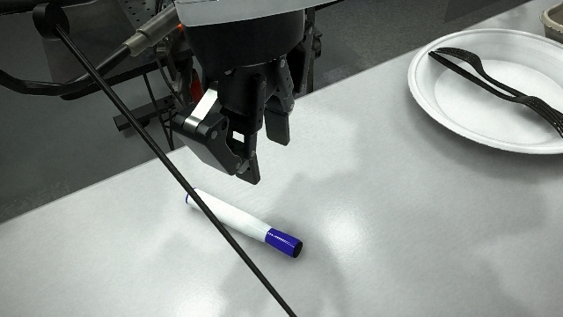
| the black plastic fork at 552,114 z-depth | 41 centimeters. |
| pixel 58,24 range from camera | 10 centimeters. |
| farther from camera (pixel 276,16 vs pixel 289,81) | Pixel 289,81. |
| Euclidean pixel 58,24–the black plastic fork at 552,114 | 47 centimeters. |
| pixel 242,70 distance to camera | 23 centimeters. |
| pixel 227,173 z-depth | 26 centimeters. |
| Distance (pixel 242,70, pixel 289,81) | 6 centimeters. |
